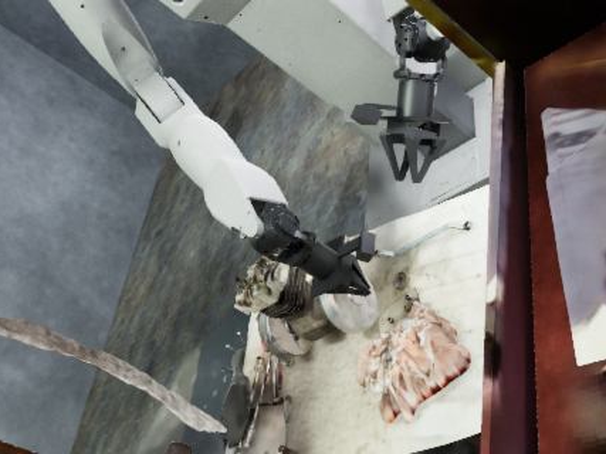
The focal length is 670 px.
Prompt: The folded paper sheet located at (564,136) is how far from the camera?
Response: The estimated depth of the folded paper sheet located at (564,136) from the camera is 71 cm.

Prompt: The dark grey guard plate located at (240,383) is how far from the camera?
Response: The estimated depth of the dark grey guard plate located at (240,383) from the camera is 144 cm.

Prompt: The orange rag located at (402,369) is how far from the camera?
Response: The estimated depth of the orange rag located at (402,369) from the camera is 108 cm.

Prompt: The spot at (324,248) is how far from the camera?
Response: The estimated depth of the spot at (324,248) from the camera is 109 cm.

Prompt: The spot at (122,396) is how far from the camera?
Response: The estimated depth of the spot at (122,396) from the camera is 274 cm.

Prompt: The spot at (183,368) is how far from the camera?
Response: The estimated depth of the spot at (183,368) from the camera is 245 cm.

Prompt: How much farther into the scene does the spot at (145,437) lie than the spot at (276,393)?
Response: The depth of the spot at (145,437) exceeds that of the spot at (276,393) by 106 cm.

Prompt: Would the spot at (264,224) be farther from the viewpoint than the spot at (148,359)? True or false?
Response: false

